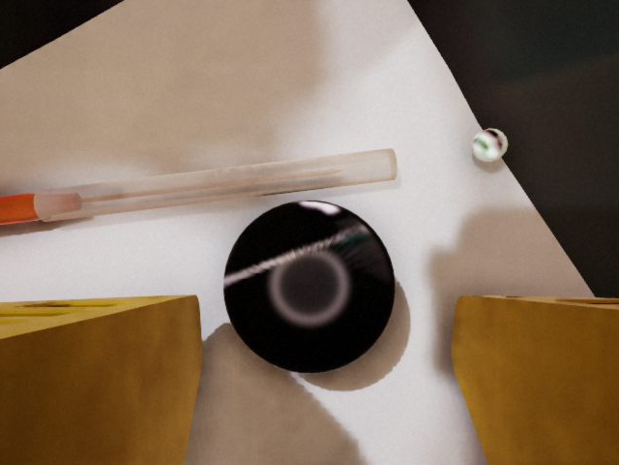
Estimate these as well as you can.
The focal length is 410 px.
**Along the viewing direction, how far away is the surface at [566, 174]?**
3.8 in.

**Looking at this photo, what's the depth of the black cap @ [317, 315]?**
2.8 in.

**The black cap @ [317, 315] is how far from the surface at [227, 40]?**
2.7 in.

**The surface at [180, 217] or the surface at [234, 318]: which one is nearer the camera?**
The surface at [234, 318].

